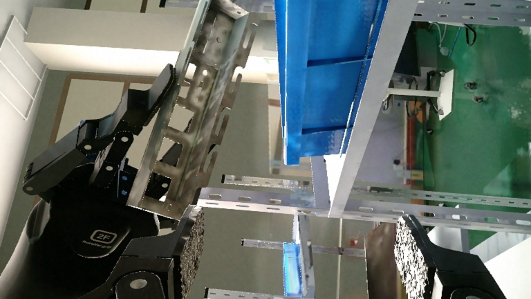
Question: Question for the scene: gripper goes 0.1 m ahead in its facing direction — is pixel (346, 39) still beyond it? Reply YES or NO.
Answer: YES

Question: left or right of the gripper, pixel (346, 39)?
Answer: The side of the gripper that pixel (346, 39) is on is the right.

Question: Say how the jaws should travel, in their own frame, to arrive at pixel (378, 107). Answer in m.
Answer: The TCP reaches pixel (378, 107) after a tool-frame translation of 0.086 m right, 0.037 m down and 0.308 m forward.

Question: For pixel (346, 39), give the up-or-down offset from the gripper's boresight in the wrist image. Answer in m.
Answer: Viewed through the wrist-mounted camera, pixel (346, 39) is displaced vertically from the gripper's boresight by 0.036 m up.

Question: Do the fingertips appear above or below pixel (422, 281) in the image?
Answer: In the image, the fingertips are above pixel (422, 281).

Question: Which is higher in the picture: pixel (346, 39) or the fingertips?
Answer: Pixel (346, 39) is higher in the picture.

